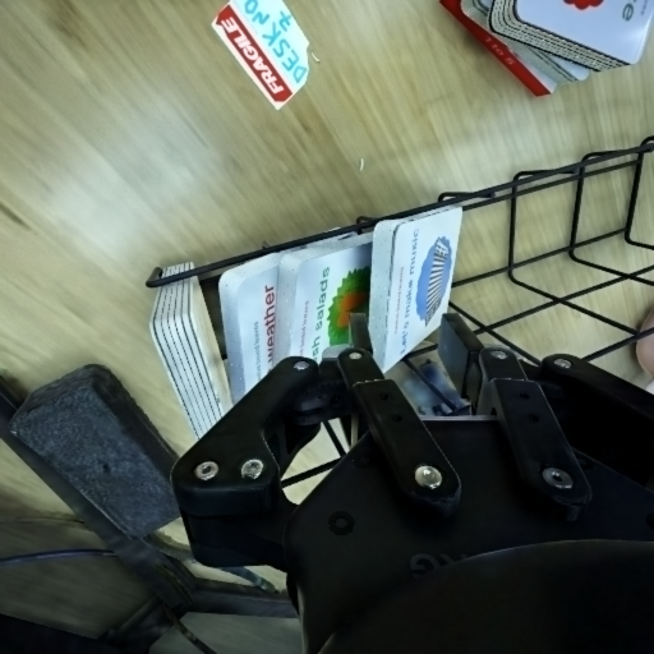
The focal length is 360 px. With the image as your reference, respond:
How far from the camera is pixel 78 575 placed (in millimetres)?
291

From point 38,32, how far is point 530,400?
254 mm

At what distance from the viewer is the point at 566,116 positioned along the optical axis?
27.8 cm

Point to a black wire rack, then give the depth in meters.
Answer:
[151,279], 0.185 meters

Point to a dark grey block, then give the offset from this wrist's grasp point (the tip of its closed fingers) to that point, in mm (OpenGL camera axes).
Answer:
(78,428), offset (-182, -58, -44)

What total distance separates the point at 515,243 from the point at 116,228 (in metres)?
0.297

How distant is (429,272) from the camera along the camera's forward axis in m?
0.240

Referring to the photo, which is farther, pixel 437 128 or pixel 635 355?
pixel 635 355

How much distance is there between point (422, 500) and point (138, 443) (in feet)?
0.720

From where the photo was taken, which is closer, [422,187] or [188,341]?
[188,341]

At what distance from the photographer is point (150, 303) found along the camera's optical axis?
230 mm

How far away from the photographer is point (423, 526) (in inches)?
2.73

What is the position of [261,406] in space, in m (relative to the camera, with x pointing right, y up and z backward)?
(-0.018, -0.022, -0.100)

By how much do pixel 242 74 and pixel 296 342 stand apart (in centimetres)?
15.1

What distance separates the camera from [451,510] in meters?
0.070

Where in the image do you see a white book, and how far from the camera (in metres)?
(170, 331), 0.140 metres

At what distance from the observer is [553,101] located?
0.883 feet

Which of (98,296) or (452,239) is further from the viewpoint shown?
(452,239)

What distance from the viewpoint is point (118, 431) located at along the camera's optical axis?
0.224m

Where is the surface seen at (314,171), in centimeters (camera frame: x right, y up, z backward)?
(-0.8, 9.9, -23.3)
